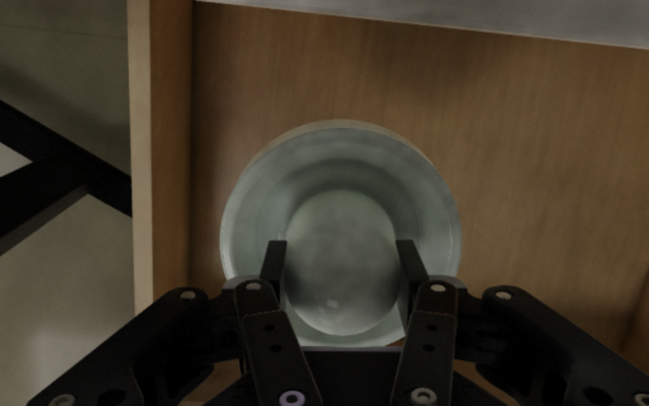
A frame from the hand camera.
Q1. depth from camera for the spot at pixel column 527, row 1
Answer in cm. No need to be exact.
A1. Roughly 19 cm

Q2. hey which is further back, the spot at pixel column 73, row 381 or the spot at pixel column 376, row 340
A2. The spot at pixel column 376, row 340

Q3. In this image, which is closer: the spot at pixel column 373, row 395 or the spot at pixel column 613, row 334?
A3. The spot at pixel column 373, row 395

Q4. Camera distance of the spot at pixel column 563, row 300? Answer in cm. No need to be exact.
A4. Roughly 42 cm

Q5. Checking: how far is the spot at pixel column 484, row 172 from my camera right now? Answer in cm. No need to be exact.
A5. Roughly 38 cm

